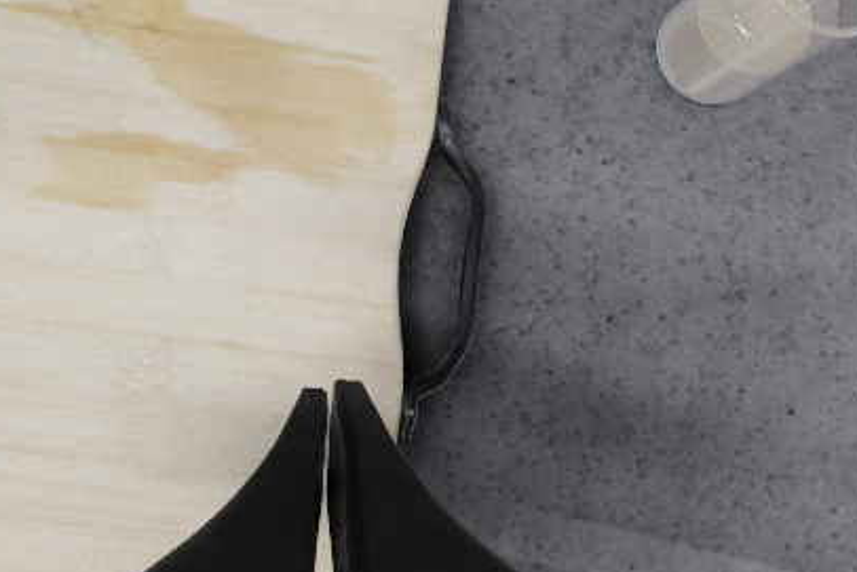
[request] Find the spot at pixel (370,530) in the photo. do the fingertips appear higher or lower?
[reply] higher
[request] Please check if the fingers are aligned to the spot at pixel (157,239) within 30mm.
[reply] nope
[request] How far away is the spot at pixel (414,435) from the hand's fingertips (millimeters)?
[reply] about 94mm
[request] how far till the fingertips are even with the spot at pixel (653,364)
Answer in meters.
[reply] about 0.084m
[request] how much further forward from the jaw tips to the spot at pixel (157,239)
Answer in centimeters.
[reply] about 8.0cm
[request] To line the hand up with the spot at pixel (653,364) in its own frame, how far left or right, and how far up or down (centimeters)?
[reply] right 11.9cm; down 4.0cm
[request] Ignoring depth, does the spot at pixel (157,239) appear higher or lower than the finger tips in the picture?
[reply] higher
